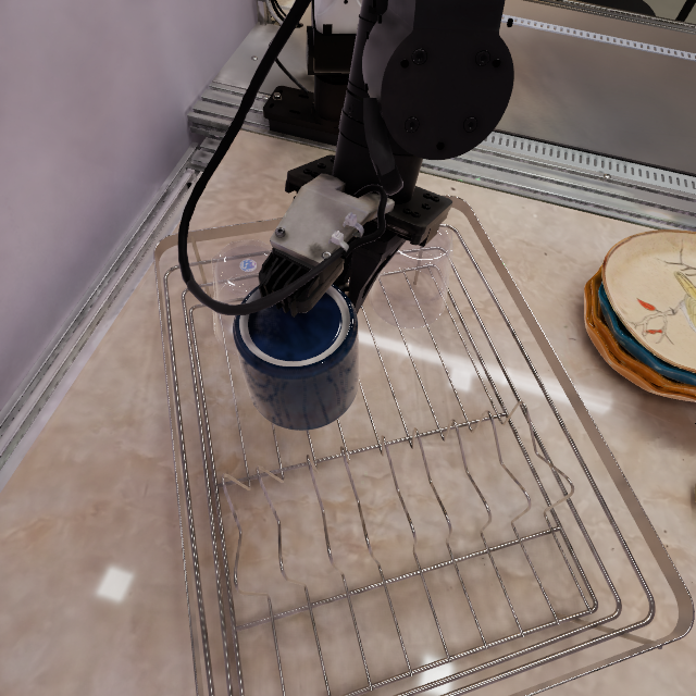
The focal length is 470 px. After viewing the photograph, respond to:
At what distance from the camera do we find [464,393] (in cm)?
49.6

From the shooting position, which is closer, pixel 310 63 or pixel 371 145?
pixel 371 145

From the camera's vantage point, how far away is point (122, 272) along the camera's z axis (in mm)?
564

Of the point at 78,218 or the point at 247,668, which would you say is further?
the point at 78,218

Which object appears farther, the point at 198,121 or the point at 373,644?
the point at 198,121

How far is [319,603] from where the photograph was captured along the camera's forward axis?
36.2cm

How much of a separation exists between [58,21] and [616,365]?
64.7 cm

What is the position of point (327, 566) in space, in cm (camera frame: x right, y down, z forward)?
(-1.7, 18.5, 40.2)

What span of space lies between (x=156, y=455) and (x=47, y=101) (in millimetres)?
355

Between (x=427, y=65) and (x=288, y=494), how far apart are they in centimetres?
35.5

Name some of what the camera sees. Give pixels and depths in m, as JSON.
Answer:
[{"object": "orange dotted plate", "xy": [614, 363], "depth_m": 0.500}, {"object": "metal wire dish rack", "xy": [685, 604], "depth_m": 0.304}]

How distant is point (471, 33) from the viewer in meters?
0.19

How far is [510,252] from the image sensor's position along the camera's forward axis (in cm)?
60.3

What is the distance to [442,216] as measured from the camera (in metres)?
0.32

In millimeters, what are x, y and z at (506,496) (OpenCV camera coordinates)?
(148, 139, 443)

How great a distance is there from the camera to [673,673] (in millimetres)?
378

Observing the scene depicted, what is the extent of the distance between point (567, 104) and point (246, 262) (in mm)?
661

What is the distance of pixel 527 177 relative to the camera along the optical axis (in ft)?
2.23
